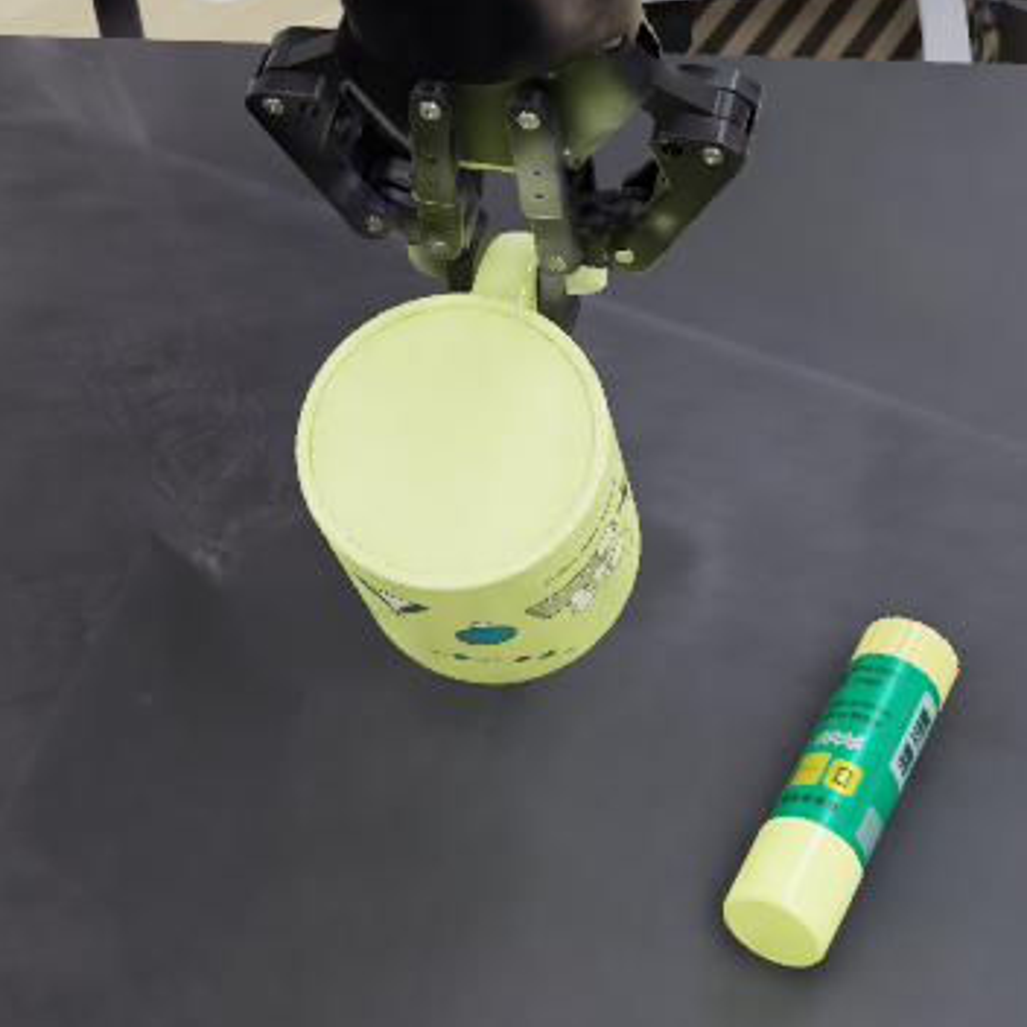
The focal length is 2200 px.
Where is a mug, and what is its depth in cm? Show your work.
Position in the image: (514, 477)
Opposite edges: (329, 542), (609, 416)
Size in the image = √((609 - 329)² + (542 - 416)²) = 307 px
Real size ≈ 8.0 cm
Depth = focal length × real size / size in the image = 2200 × 8.0 / 307 = 57.3 cm
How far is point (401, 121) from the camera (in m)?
0.574
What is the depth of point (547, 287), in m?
0.606
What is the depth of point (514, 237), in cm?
62.3
